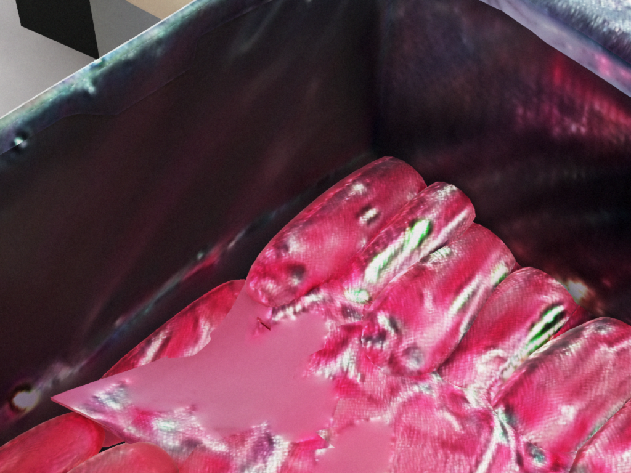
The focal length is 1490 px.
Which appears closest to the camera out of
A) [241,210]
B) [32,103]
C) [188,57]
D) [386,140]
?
[32,103]

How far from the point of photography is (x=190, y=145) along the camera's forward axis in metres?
0.650

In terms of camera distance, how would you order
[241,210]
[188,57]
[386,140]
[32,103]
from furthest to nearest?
[386,140] > [241,210] > [188,57] > [32,103]

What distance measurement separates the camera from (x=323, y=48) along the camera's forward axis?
0.680 m

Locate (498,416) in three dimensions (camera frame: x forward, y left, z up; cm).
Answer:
(65.0, -8.0, -7.9)

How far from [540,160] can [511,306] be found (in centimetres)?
7.0

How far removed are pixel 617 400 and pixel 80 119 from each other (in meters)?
0.266

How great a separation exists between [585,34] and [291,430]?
20.9 cm

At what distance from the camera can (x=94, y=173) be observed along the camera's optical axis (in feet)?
2.001

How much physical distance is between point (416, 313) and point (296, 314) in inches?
2.18

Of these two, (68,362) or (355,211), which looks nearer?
(68,362)

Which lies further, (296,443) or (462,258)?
(462,258)

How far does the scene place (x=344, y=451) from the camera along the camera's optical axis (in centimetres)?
63.3

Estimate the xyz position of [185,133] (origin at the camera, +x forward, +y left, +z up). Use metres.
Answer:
(0.643, 0.056, 0.044)

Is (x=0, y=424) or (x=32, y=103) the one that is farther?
(x=0, y=424)

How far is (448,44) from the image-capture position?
68.9cm

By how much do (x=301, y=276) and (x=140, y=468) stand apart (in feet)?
0.438

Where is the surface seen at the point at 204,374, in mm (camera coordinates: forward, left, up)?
(664, 49, -62)

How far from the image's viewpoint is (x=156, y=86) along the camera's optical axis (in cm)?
61.4

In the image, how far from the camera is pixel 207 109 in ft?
2.121

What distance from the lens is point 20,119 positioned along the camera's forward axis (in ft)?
1.864

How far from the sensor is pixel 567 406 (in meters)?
0.650

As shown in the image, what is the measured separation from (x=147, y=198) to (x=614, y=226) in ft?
0.681
